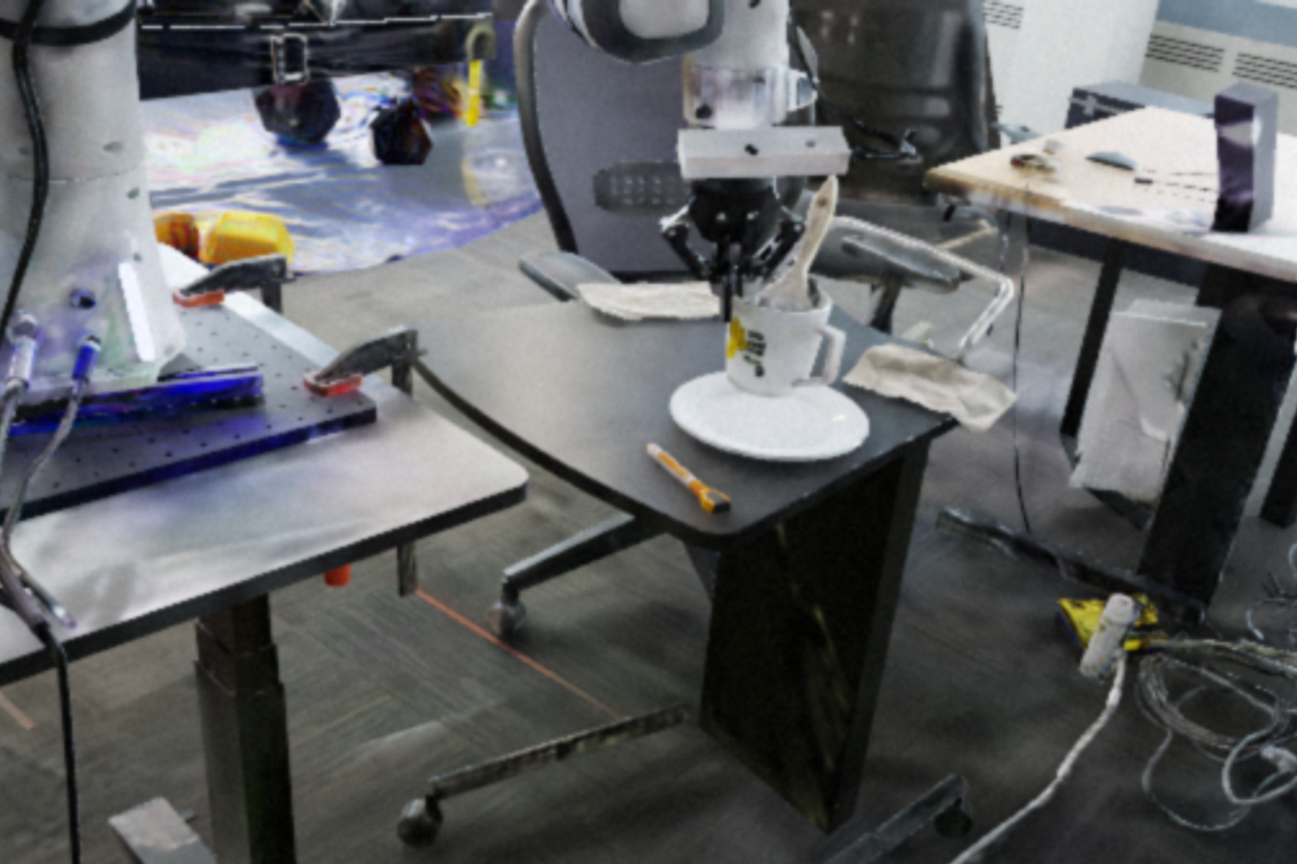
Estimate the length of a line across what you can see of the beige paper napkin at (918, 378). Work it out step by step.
Real size ≈ 15.9 cm
Endpoints: (861, 356), (1003, 412)
Size in pixels = √((1003 - 861)² + (412 - 356)²) = 153 px
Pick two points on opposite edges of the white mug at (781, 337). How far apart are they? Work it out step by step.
Real size ≈ 11.0 cm
Endpoints: (727, 337), (845, 337)
Size in pixels = 845 - 727 = 118 px
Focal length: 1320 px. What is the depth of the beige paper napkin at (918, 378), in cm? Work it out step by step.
Depth = focal length · real size / size in pixels = 1320 · 15.9 / 153 = 137.2 cm
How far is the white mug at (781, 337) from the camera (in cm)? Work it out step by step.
Depth = focal length · real size / size in pixels = 1320 · 11.0 / 118 = 123.1 cm
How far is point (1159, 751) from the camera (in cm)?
201.3
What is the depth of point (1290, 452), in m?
2.673
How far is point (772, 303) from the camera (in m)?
1.222
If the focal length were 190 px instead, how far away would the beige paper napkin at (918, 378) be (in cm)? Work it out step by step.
Depth = focal length · real size / size in pixels = 190 · 15.9 / 153 = 19.7 cm
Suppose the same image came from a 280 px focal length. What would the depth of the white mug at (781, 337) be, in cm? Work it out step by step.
Depth = focal length · real size / size in pixels = 280 · 11.0 / 118 = 26.1 cm
